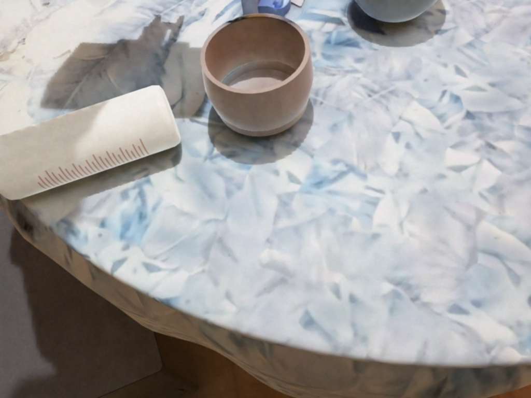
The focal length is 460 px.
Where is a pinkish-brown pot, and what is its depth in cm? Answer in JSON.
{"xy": [242, 71], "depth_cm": 49.1}
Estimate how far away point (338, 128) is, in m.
0.459
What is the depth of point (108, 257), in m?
0.416
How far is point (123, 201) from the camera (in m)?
0.443
